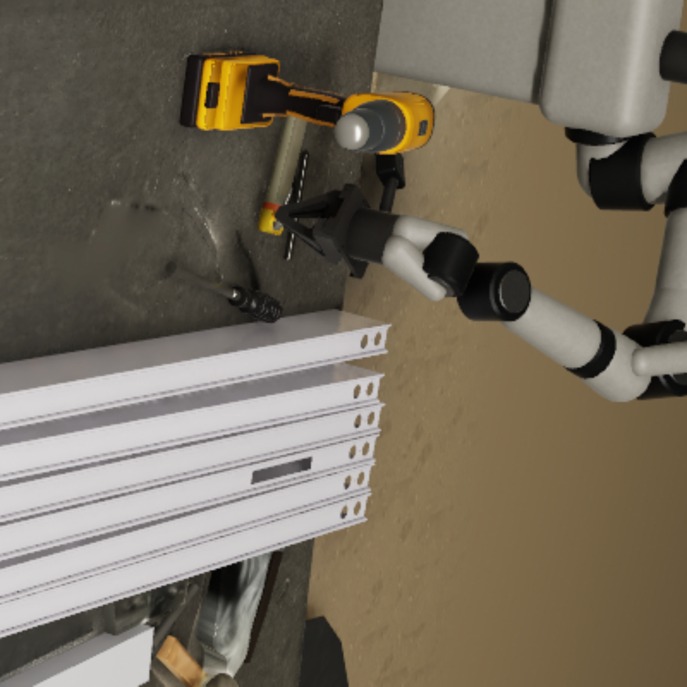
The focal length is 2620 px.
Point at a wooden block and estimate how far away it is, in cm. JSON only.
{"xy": [169, 653], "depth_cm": 299.2}
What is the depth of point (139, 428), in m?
2.702
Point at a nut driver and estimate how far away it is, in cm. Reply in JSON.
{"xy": [261, 303], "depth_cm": 295.8}
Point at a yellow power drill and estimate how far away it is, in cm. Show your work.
Position in the image: (370, 126)
Edge pixels: (183, 84), (434, 120)
Apparent size = sqrt((434 - 183)^2 + (120 - 84)^2) = 254 px
Actual size ≈ 26.5 cm
Distance = focal length * actual size / apparent size = 2620 * 26.5 / 254 = 273.3 cm
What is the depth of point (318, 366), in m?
3.125
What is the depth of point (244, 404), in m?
2.880
